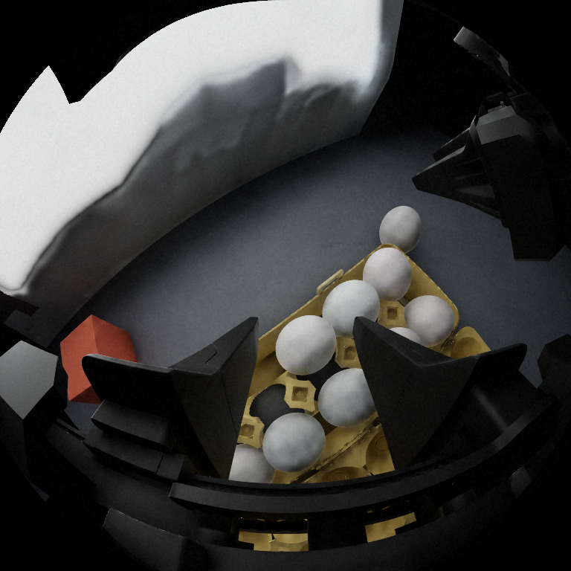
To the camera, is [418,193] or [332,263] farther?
[418,193]

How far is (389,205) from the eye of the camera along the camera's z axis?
0.239 m

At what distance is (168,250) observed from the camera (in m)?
0.234

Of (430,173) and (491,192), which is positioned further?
(430,173)

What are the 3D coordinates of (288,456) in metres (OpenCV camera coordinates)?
(0.001, 0.092, 0.096)

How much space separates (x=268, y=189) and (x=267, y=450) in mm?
270

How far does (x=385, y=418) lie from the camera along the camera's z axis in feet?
0.230

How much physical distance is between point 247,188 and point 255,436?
26.9 centimetres

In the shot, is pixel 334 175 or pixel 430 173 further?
pixel 334 175

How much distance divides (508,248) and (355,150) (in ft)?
0.914

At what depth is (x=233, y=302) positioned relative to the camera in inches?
7.84

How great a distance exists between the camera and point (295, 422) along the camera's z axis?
11.5 centimetres

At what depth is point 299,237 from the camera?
8.86 inches

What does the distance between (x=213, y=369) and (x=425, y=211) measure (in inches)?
11.35

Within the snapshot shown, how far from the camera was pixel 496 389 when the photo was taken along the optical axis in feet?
0.109

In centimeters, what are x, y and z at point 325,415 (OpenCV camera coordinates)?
(2.5, 8.1, 12.2)

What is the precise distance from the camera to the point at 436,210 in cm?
23.3
